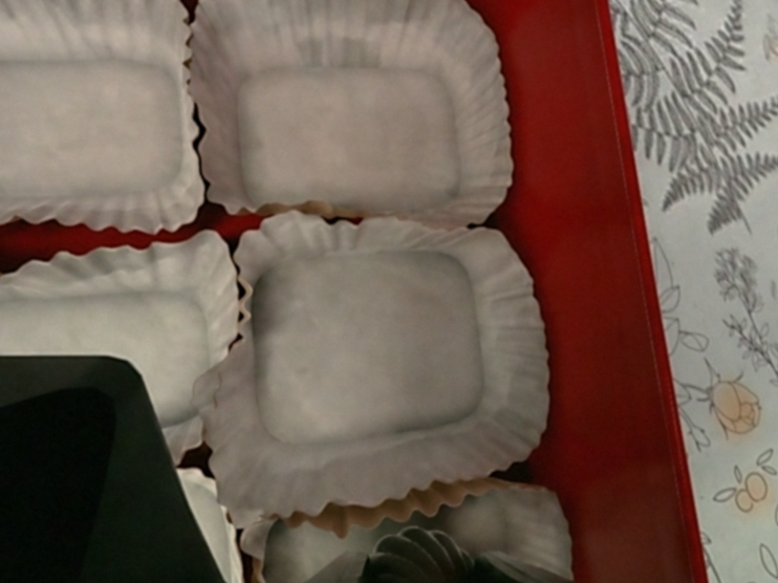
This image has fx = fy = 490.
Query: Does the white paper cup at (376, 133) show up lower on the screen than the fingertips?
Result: no
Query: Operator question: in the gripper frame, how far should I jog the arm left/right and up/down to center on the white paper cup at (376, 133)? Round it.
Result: left by 0.01 meters and up by 0.08 meters
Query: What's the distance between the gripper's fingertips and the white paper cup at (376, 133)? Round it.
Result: approx. 0.11 meters
